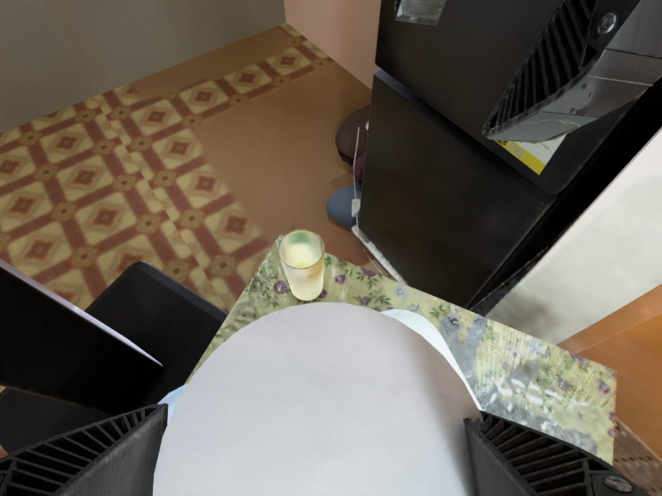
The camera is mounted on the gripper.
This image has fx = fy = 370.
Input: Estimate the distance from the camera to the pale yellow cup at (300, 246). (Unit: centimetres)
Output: ~58.1 centimeters.
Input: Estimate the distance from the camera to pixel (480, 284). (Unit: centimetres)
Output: ~101.6 centimeters.
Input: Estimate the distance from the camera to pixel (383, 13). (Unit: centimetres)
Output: ~78.6 centimeters.
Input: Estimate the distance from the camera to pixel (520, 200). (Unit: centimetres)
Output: ~74.6 centimeters.
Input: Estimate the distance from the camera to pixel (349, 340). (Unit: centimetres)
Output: ~12.1 centimeters.
